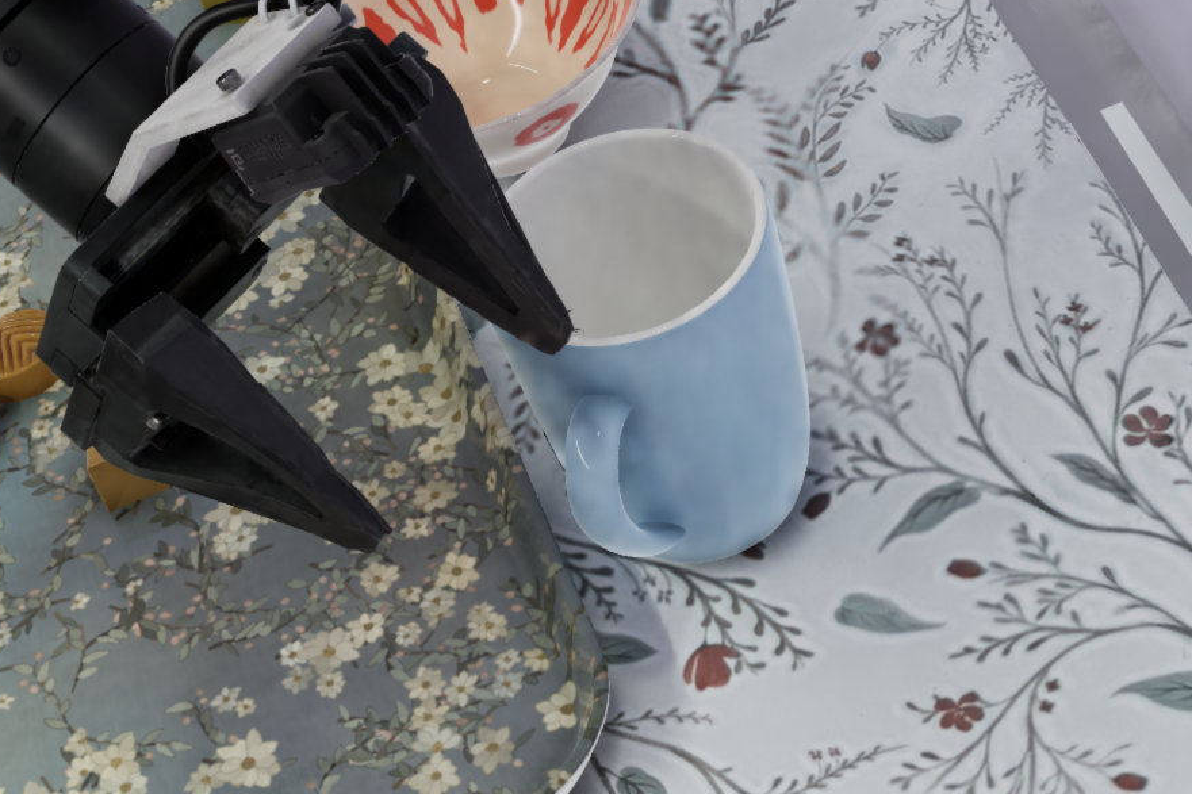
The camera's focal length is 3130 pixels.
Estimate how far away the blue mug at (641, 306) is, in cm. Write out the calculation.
Actual size ≈ 12.8 cm
Endpoints: (607, 134), (692, 562)
Apparent size = sqrt((692 - 607)^2 + (562 - 134)^2) = 436 px
Depth = focal length * actual size / apparent size = 3130 * 12.8 / 436 = 91.9 cm
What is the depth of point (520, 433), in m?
0.977
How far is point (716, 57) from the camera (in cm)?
107.1
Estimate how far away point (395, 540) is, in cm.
95.1
